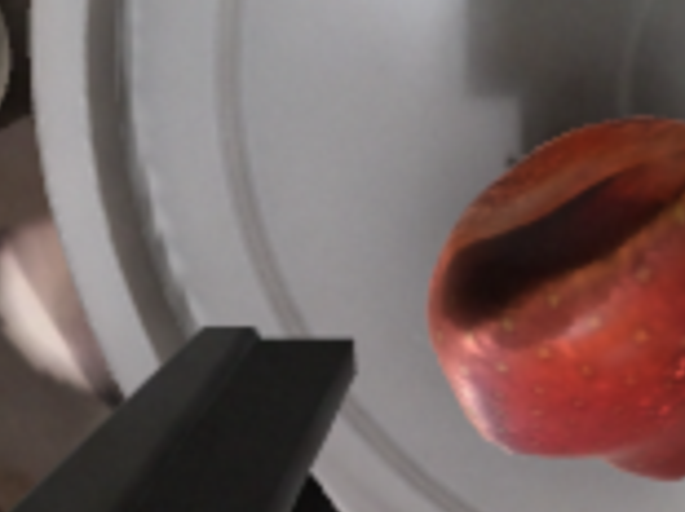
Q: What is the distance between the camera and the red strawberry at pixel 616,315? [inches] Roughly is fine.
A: 5 in
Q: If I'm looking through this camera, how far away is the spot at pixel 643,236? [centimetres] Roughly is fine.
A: 12 cm
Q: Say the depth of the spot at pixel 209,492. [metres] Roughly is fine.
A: 0.08 m
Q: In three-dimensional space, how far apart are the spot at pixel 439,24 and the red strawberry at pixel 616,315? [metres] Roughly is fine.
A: 0.04 m
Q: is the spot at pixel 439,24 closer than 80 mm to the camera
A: No
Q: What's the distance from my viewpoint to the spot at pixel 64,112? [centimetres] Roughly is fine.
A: 15 cm
